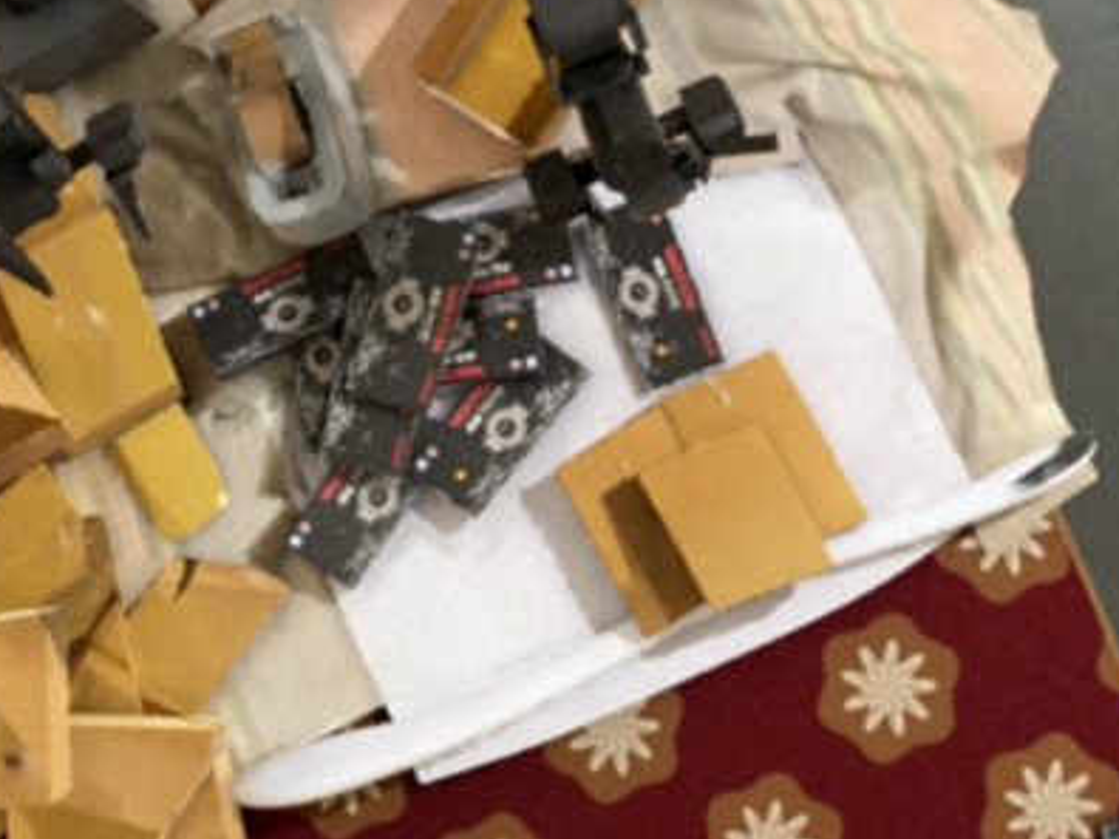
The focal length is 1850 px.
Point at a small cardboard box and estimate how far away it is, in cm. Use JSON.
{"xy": [188, 486], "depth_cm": 182.8}
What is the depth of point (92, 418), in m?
1.787
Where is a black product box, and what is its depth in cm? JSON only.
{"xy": [686, 333], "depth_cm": 179.2}
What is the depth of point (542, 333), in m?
1.829
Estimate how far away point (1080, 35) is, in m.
2.294
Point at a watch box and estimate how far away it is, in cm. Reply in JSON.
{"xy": [474, 437], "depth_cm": 178.9}
